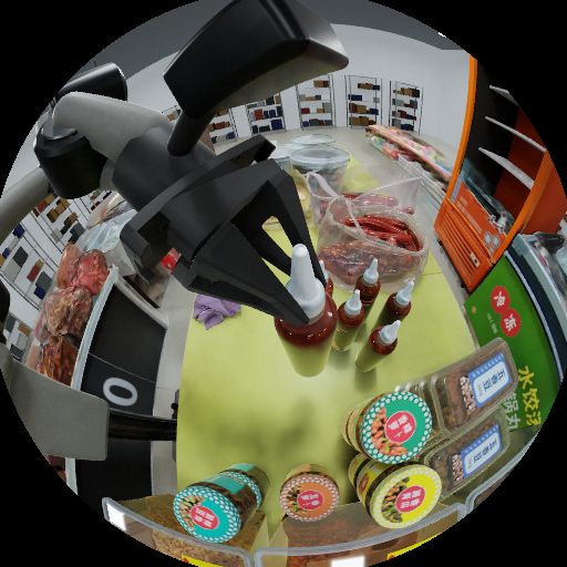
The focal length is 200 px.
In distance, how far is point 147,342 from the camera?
1.19 meters

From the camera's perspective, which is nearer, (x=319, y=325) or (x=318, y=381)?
(x=319, y=325)

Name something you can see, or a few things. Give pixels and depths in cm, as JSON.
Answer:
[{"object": "snack tub", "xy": [455, 403], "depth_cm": 16.0}, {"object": "sauce bottle", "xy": [302, 354], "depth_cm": 15.8}, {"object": "teal lidded glass jar", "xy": [229, 486], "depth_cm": 18.1}, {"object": "yellow lidded jar", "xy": [377, 480], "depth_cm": 15.2}]

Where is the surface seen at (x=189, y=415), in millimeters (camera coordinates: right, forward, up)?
(-226, 383, -319)

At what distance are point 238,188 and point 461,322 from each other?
2.084 feet

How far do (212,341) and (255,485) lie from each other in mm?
365

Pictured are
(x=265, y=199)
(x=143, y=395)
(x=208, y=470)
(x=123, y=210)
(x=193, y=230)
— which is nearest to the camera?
(x=193, y=230)

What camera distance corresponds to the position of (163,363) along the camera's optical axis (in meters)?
1.27

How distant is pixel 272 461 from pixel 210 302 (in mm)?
428

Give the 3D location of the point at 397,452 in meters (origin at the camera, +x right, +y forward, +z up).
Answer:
(0.135, 0.156, -0.201)

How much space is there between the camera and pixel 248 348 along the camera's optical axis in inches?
18.82

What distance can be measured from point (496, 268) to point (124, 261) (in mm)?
2408

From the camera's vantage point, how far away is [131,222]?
0.06 metres

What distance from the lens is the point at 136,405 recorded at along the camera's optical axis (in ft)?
2.98

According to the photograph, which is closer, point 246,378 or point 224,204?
point 224,204

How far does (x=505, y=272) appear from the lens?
688 mm

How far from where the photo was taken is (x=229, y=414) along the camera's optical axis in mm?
382

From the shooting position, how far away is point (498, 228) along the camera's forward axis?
857mm
